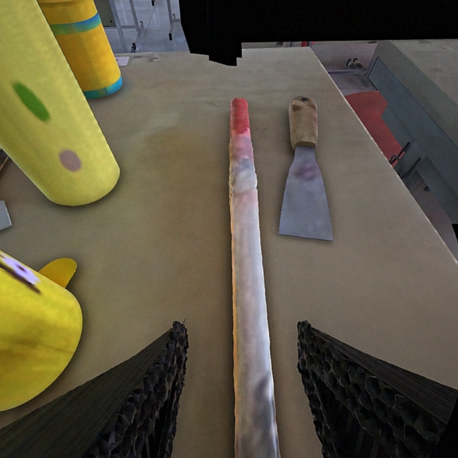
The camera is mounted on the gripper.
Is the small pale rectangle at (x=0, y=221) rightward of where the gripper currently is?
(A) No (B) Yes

A

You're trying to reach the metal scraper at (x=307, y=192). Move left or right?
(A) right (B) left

A

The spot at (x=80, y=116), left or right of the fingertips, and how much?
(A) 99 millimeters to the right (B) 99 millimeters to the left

B

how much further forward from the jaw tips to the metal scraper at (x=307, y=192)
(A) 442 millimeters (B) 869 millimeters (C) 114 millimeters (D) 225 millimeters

C

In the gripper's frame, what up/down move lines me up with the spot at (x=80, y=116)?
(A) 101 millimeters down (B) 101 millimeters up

B

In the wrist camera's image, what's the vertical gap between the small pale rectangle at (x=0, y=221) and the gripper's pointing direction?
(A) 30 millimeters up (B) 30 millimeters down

A

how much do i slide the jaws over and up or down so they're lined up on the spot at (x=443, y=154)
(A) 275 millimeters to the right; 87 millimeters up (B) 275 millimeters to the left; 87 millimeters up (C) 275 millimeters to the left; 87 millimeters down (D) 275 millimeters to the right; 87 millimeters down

A

